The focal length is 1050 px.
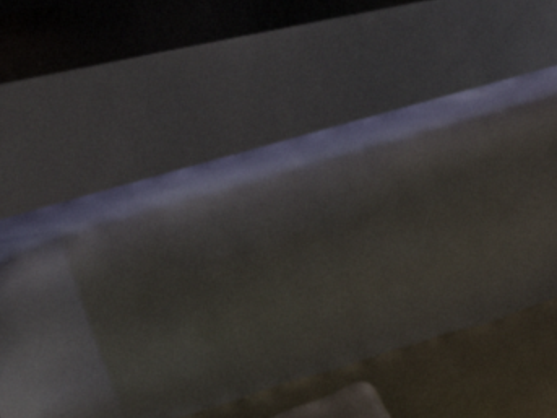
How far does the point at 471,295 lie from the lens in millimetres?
333

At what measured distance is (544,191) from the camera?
31.5cm

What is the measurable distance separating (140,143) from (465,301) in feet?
0.507

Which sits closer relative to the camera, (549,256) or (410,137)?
(410,137)

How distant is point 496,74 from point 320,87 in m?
0.077

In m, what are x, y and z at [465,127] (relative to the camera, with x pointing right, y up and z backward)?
(0.051, 0.022, -0.284)

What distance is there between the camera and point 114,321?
11.07 inches

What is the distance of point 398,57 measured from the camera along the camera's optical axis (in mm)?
461

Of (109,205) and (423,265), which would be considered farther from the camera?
(423,265)

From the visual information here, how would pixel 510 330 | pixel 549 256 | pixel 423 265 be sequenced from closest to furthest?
1. pixel 510 330
2. pixel 423 265
3. pixel 549 256

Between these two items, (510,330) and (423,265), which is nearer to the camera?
(510,330)

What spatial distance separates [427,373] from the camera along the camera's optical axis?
0.234 m

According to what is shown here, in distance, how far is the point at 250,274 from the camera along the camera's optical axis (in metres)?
0.289

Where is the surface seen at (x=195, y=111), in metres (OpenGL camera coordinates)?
(-0.034, 0.040, -0.436)

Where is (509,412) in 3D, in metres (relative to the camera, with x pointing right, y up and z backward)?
(0.050, -0.044, -0.227)

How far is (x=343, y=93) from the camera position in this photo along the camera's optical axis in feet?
1.456

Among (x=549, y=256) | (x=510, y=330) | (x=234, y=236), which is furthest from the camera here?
(x=549, y=256)

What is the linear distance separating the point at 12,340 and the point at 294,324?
83mm

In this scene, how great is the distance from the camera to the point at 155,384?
0.993 ft

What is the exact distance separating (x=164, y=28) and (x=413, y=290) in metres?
1.537

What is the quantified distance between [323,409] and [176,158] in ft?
0.769

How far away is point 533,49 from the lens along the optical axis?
46.5 cm

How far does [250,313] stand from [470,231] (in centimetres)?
7.1
